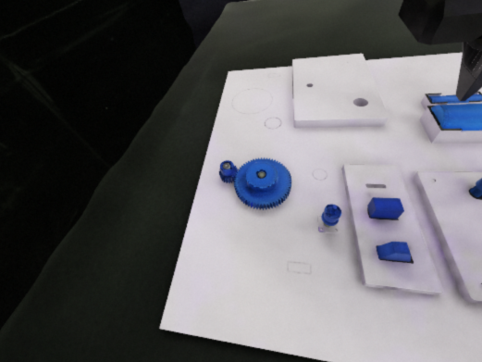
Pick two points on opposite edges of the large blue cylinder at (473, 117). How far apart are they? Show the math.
Physical size ≈ 2.7 cm
Edges: (473, 103), (473, 130)
Size in the image = 130 - 103 = 27 px
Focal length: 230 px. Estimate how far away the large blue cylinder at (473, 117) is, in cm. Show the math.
Distance from the camera = focal length × physical size / size in the image = 230 × 2.7 / 27 = 23.0 cm
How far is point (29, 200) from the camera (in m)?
0.61
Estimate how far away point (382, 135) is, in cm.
26.7
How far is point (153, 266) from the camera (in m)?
0.23
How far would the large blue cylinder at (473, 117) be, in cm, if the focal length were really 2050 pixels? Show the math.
Distance from the camera = focal length × physical size / size in the image = 2050 × 2.7 / 27 = 205.0 cm
